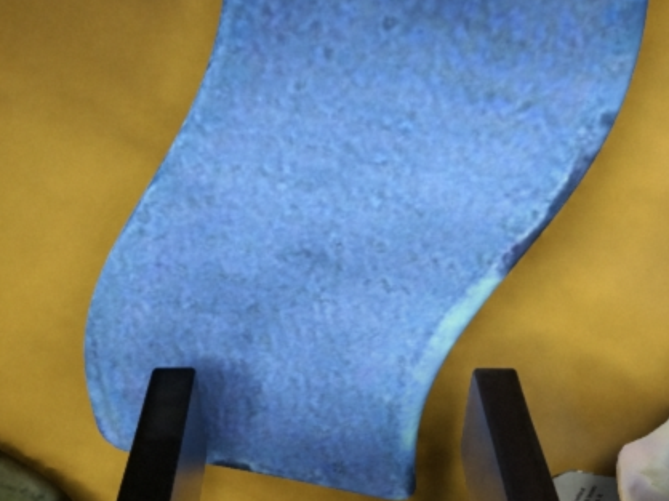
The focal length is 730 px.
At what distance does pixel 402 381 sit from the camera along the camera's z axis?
13.0 cm

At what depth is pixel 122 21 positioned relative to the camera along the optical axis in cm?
12.5

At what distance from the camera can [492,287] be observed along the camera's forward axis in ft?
0.40

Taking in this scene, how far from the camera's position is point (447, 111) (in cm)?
11.0

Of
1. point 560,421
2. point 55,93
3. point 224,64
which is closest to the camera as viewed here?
point 224,64

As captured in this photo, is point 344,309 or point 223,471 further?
point 223,471

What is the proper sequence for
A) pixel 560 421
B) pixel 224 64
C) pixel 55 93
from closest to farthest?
pixel 224 64
pixel 55 93
pixel 560 421

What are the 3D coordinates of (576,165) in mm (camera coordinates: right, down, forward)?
(38, -13, 114)

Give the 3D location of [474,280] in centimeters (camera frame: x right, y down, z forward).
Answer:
(2.3, 0.5, 12.2)

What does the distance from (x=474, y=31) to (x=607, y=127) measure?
2.6 centimetres

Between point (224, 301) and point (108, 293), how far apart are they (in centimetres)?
2.0

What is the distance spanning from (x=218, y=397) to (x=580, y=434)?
0.270 ft

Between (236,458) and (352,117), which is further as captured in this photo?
(236,458)

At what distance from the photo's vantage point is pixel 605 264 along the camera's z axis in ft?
0.48

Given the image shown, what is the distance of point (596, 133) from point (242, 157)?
5.4cm

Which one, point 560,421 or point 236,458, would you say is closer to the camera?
point 236,458

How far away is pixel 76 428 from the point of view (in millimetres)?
159

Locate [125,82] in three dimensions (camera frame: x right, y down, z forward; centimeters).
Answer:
(-3.7, -3.0, 12.9)

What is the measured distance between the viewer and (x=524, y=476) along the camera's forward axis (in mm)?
102

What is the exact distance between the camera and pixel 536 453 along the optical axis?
10.5cm

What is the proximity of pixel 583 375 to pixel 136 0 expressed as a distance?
115 mm

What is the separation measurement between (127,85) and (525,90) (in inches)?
2.71

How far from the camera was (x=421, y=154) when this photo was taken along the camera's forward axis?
11.3 centimetres
